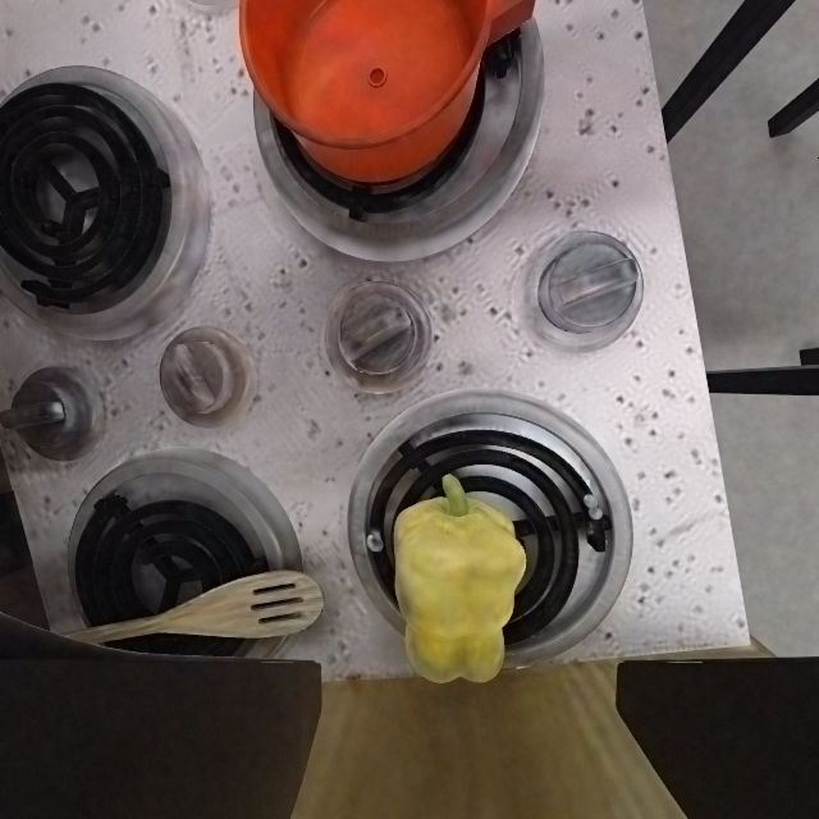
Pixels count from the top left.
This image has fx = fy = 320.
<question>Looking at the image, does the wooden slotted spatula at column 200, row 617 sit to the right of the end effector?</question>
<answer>No.</answer>
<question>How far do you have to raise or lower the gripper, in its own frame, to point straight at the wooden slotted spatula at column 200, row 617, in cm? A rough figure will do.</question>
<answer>down by 4</answer>
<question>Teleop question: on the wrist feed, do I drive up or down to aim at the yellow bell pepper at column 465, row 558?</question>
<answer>up</answer>
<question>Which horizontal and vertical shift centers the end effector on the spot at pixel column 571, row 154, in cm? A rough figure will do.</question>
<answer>right by 6, up by 17</answer>
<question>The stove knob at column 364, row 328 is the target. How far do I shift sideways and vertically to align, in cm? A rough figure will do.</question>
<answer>left by 3, up by 9</answer>
